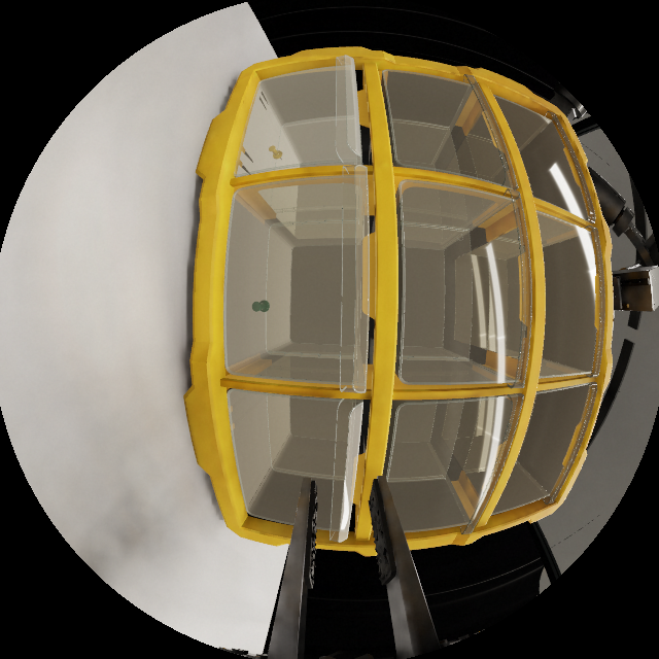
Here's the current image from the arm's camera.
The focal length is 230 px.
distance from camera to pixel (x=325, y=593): 66.0 cm
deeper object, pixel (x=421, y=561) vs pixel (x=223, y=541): pixel (x=421, y=561)
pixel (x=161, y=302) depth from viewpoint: 9.9 cm
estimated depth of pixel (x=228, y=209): 11.6 cm
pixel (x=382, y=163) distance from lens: 9.9 cm
